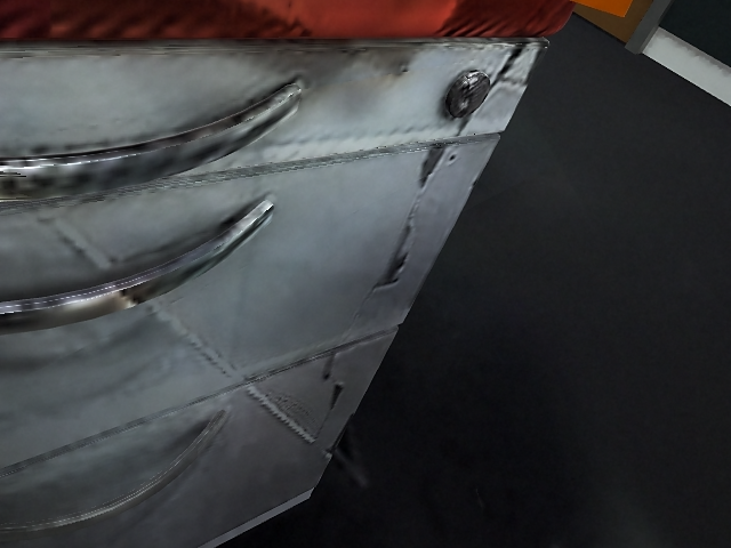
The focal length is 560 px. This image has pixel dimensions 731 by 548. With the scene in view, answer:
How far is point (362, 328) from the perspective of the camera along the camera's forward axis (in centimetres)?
34.8

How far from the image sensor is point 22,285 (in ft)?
0.60

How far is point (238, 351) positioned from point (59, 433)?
8.7 cm

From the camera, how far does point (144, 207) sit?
0.610 ft

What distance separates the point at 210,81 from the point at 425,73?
85 millimetres

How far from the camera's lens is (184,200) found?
193 mm

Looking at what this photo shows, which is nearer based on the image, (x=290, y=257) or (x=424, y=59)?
(x=424, y=59)

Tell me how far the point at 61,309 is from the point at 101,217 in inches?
1.33

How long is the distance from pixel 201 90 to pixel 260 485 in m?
0.38

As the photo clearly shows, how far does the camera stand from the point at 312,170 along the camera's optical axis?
0.713 ft

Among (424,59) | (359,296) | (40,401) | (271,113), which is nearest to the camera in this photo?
(271,113)

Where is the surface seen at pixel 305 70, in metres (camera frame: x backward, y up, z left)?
(-0.180, 0.065, 0.019)

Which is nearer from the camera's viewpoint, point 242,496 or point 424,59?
point 424,59

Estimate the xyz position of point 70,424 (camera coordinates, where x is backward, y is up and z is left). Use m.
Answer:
(-0.254, -0.068, 0.133)

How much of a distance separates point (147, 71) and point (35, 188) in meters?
0.04

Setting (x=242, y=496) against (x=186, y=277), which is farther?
(x=242, y=496)

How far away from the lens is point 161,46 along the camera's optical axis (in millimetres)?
151

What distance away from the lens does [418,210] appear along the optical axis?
282 mm

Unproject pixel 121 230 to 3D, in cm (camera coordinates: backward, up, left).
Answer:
(-18.8, 1.5, 8.1)

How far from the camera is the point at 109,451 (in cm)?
28.9

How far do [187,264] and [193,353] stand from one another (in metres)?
0.09

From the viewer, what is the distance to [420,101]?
222 millimetres

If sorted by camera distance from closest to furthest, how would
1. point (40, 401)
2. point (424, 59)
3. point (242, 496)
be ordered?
point (424, 59), point (40, 401), point (242, 496)
